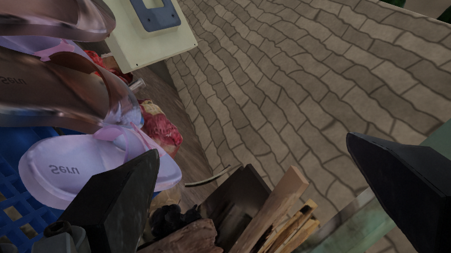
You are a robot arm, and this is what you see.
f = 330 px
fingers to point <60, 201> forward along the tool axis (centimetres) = 3.7
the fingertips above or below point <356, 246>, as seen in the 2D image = above
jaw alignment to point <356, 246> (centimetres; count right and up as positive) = [14.1, -20.4]
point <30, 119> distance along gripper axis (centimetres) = 8.2
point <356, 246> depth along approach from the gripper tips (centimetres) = 18.0
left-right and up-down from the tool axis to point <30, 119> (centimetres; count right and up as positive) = [-14.1, -1.6]
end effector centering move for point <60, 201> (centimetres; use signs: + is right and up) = [-10.6, -5.2]
